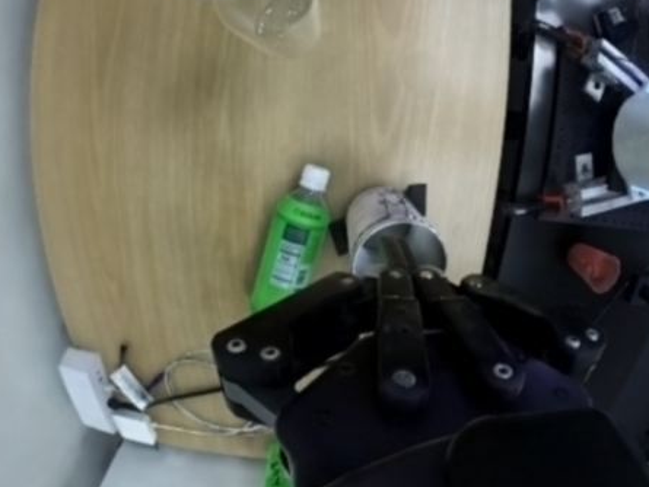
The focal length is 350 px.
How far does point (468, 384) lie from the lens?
0.078 metres

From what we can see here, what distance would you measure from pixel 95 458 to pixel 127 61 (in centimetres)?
92.0

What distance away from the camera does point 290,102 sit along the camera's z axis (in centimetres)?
40.5

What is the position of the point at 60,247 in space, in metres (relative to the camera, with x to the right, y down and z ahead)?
(-0.455, 0.010, 0.484)

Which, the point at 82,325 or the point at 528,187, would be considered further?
the point at 82,325

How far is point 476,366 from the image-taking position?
3.02 inches

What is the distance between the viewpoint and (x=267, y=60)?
1.268ft

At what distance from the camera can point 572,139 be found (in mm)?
400

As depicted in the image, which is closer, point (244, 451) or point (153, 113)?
point (153, 113)

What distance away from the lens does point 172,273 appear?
49.1 centimetres

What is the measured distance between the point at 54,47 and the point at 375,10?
19.14 inches

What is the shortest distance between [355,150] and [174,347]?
431mm

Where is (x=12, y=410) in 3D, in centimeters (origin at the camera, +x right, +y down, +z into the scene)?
(-61.2, 32.2, 43.3)

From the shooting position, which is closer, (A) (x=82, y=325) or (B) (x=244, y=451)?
(A) (x=82, y=325)

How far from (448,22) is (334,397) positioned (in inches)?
17.67

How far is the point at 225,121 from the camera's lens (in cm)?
41.4

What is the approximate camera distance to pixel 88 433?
66.4 centimetres

